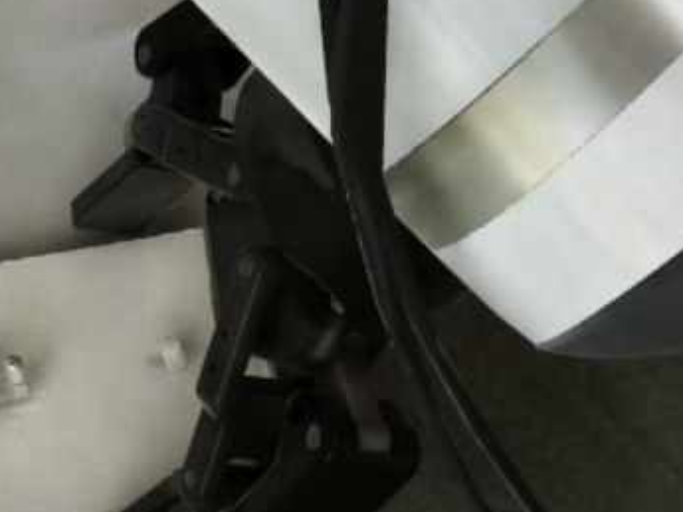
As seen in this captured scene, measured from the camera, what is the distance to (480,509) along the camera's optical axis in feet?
1.749

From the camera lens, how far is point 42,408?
33.31 inches

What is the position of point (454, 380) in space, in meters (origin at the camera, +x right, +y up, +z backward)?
(0.021, -0.023, -0.581)

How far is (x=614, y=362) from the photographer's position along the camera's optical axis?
862mm

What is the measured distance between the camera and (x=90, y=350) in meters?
0.852

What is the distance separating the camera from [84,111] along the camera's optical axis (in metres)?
0.905

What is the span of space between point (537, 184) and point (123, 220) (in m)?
0.317

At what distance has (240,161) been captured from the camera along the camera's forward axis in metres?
0.742

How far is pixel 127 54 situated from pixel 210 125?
0.084 metres

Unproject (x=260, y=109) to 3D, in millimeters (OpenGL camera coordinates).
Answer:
(-19, 34, -739)

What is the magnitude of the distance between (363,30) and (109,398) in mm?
364

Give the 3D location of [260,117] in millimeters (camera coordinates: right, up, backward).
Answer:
(-19, 32, -738)

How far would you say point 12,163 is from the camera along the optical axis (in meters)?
0.899

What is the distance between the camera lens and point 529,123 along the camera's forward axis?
553mm

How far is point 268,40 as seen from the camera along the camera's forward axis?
573mm
